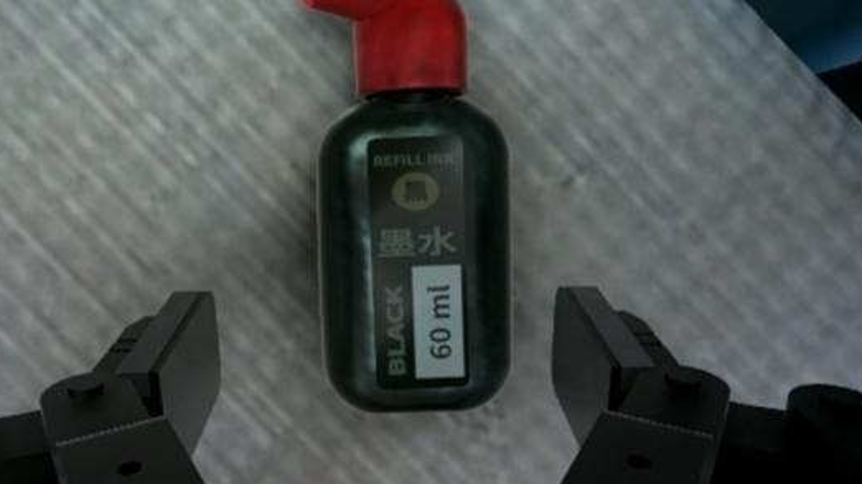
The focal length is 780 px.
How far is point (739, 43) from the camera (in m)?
0.211
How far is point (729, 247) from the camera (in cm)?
21.5
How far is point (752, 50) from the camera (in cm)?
21.1
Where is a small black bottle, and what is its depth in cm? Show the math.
Position in the image: (414, 265)
Endpoints: (318, 252), (512, 248)
Apparent size = sqrt((512 - 318)^2 + (252 - 248)^2) = 194 px
Actual size: about 4.8 cm
Depth = focal length * actual size / apparent size = 780 * 4.8 / 194 = 19.3 cm
